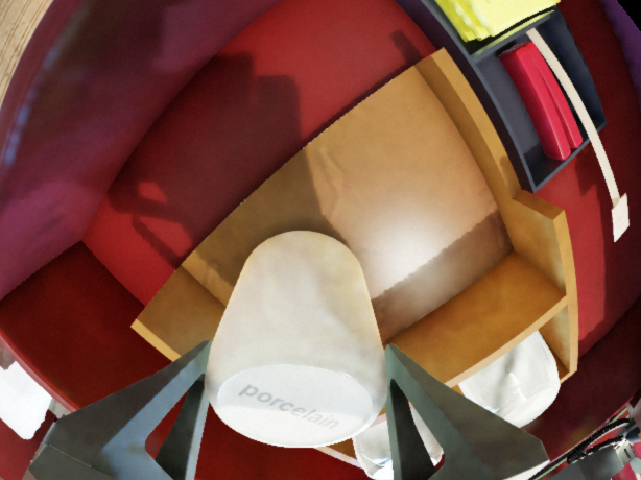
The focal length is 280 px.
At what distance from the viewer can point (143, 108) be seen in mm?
114

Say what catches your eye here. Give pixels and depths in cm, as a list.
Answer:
- white mug (276, 383): 8.3 cm
- flat off-white strip (617, 211): 12.0 cm
- red sachets (538, 101): 11.5 cm

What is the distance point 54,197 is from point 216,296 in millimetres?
123

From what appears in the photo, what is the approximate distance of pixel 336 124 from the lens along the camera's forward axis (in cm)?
13.9

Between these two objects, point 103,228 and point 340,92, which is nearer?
point 340,92

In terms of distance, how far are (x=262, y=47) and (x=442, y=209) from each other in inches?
5.49

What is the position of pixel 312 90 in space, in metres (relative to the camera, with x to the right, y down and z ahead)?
(-0.003, -0.082, 0.137)

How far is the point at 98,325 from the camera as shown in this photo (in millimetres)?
143

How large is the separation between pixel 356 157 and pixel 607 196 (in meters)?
0.242

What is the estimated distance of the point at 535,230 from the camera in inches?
4.75

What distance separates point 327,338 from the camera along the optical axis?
0.081 m

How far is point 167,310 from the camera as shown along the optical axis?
136mm

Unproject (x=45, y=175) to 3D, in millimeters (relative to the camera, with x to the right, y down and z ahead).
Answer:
(-118, -31, 76)

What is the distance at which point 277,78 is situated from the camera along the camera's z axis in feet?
0.438

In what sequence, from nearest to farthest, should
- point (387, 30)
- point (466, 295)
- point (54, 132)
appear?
point (54, 132)
point (387, 30)
point (466, 295)

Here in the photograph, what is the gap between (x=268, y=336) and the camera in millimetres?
80

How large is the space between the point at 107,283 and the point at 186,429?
0.151 m

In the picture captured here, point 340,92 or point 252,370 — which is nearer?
point 252,370
